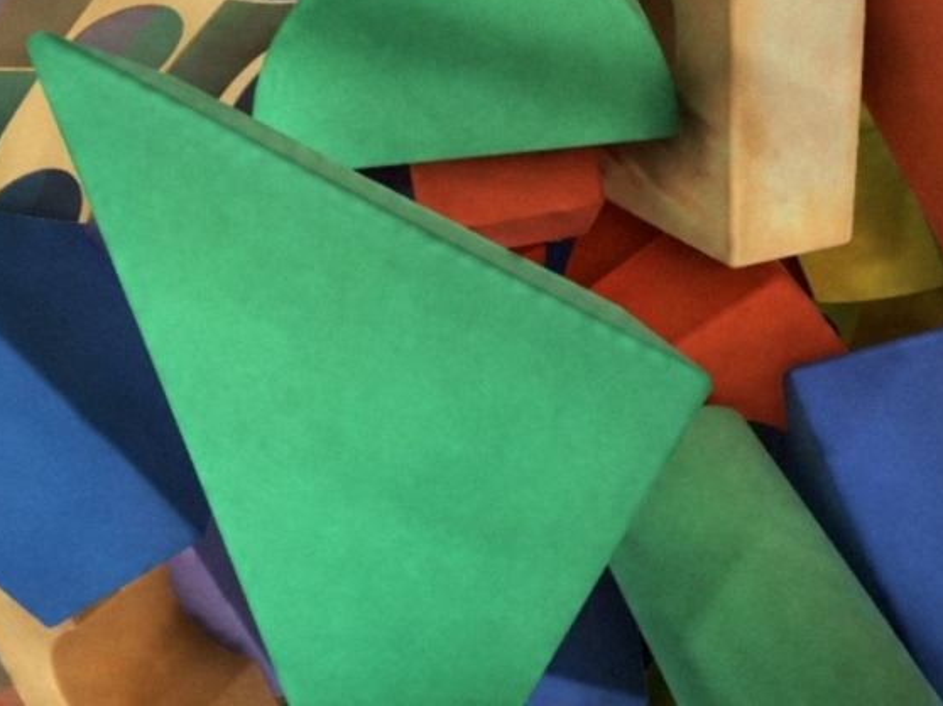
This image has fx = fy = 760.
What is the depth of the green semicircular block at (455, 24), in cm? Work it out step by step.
Real size ~ 6.3 cm
Endpoints: (270, 44), (641, 6)
Apparent size = sqrt((641 - 270)**2 + (44 - 6)**2) = 373 px
Depth = focal length * real size / apparent size = 760 * 6.3 / 373 = 12.8 cm
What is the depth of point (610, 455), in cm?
7.6
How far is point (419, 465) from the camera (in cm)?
7.7
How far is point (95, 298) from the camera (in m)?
0.144
